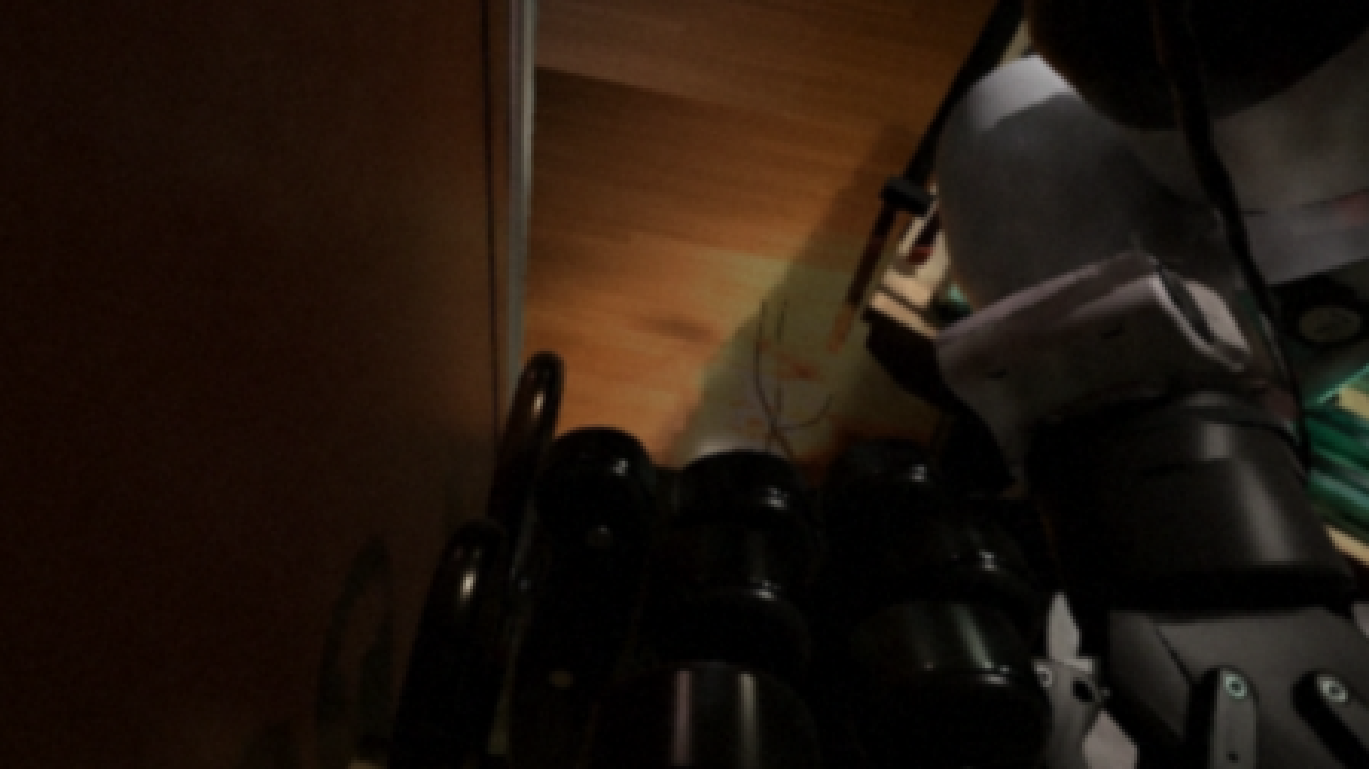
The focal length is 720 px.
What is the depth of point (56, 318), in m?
0.069
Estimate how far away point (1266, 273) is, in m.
0.268
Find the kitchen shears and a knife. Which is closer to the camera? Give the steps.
Kitchen shears: at (458, 678), depth ~ 8.9 cm
Knife: at (577, 633), depth ~ 13.9 cm
Depths: 8.9 < 13.9
Answer: kitchen shears
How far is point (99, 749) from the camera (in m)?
0.090
